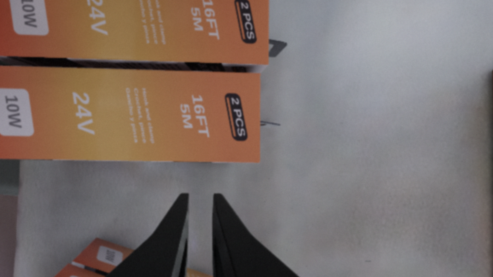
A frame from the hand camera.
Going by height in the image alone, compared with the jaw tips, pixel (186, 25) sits higher.
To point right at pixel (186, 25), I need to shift 8 millimetres to the left and 48 millimetres up.
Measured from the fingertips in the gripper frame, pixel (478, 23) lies 273 millimetres to the right, 30 millimetres up and 220 millimetres forward.
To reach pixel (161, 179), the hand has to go left.
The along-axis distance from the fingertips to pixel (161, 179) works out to 139 millimetres.
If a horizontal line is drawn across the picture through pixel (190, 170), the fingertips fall below it.
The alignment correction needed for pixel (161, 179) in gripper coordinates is 37 millimetres to the left and 93 millimetres down.
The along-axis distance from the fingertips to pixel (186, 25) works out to 103 millimetres.
